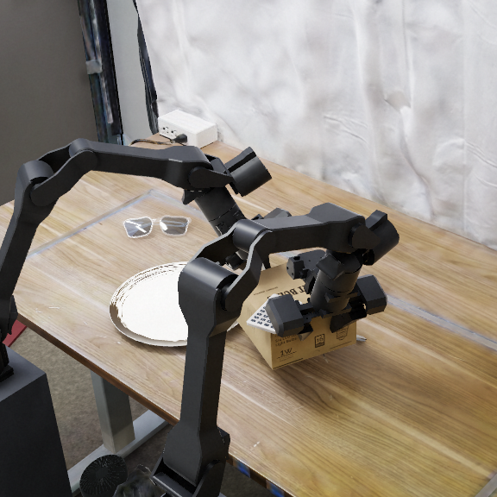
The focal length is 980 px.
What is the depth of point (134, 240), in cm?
203.0
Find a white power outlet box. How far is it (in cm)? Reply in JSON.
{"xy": [200, 134], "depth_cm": 233.5}
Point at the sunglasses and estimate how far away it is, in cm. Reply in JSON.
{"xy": [130, 227], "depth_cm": 203.4}
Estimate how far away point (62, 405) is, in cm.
291.0
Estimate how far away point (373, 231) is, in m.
1.448
